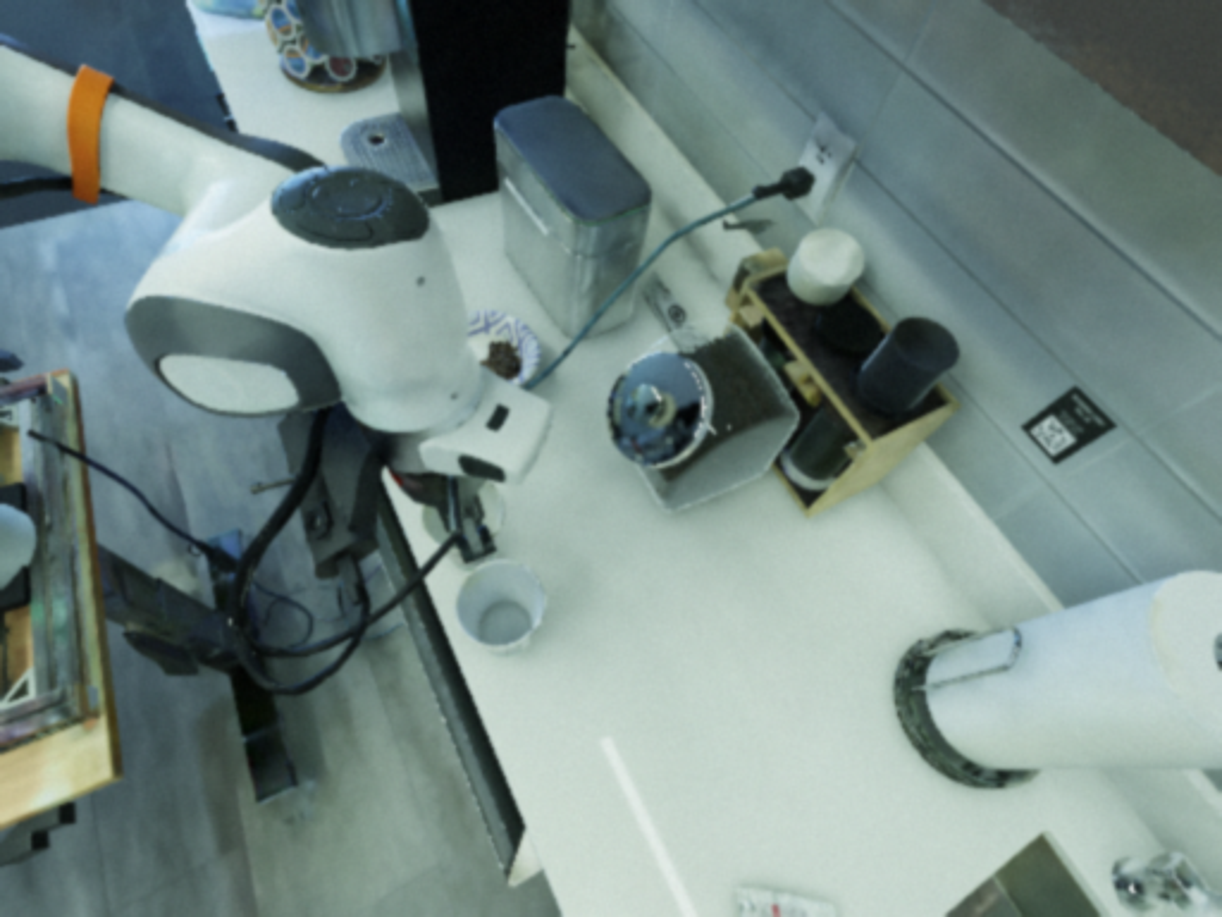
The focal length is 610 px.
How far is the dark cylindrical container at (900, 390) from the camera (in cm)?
61.9
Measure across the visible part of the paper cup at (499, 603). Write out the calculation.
Real span ≈ 8.8 cm
Edge pixels: (466, 637), (532, 571)
Span in pixels = √((532 − 466)² + (637 − 571)²) = 93 px
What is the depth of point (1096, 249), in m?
0.518
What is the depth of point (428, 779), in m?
1.379
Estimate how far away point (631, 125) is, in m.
1.059
